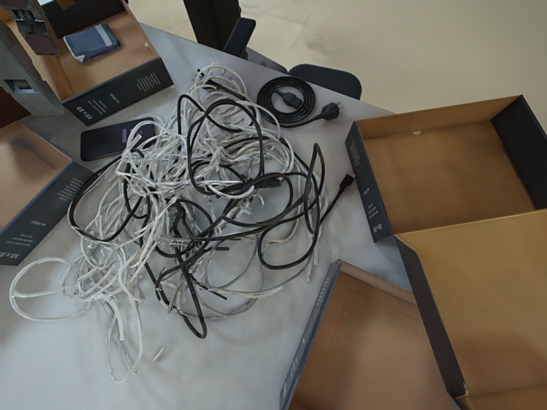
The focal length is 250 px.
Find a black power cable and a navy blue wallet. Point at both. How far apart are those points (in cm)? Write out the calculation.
Black power cable: pixel (304, 86), depth ≈ 60.6 cm
Navy blue wallet: pixel (90, 49), depth ≈ 64.3 cm
Difference across the image ≈ 56.6 cm
Depth difference = 64.3 - 60.6 = 3.7 cm
Total distance = √(difference across the image² + depth difference²) = √(56.6² + 3.7²) = 56.7 cm
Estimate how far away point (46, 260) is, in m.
0.421
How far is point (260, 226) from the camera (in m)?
0.352
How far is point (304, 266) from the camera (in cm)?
42.3
